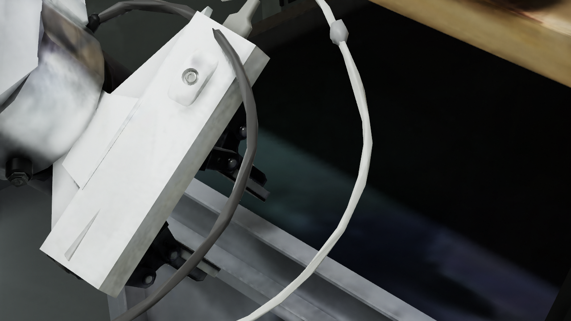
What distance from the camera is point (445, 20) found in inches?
31.55

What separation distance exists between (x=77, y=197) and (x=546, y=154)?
382 mm

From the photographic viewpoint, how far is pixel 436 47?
1.188m

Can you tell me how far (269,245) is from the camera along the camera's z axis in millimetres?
974

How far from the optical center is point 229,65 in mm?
778

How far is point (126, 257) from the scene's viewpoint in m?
0.775

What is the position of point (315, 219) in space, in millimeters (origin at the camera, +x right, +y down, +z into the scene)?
(18, 35, 1014)

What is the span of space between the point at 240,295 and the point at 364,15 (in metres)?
0.275

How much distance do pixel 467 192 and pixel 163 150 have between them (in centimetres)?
30.5

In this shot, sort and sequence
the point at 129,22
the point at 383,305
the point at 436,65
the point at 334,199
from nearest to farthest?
the point at 383,305
the point at 334,199
the point at 436,65
the point at 129,22

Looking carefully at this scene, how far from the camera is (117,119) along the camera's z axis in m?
0.791

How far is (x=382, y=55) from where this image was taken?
1.183 m

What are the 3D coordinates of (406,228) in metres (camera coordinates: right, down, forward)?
(0.071, 0.040, 1.001)

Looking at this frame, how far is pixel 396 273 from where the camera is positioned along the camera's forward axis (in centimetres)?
96.4

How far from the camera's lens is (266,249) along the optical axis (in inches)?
39.43

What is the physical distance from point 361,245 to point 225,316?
0.437 ft

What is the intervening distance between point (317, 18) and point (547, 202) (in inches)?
10.95

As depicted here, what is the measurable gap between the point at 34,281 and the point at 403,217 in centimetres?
58.5

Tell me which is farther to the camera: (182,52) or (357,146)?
(357,146)

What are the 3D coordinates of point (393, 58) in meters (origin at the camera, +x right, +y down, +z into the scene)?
(0.075, -0.071, 1.178)

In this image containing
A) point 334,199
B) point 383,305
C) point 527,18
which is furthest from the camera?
point 334,199

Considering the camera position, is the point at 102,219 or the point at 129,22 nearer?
the point at 102,219

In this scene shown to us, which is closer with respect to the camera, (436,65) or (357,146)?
(357,146)
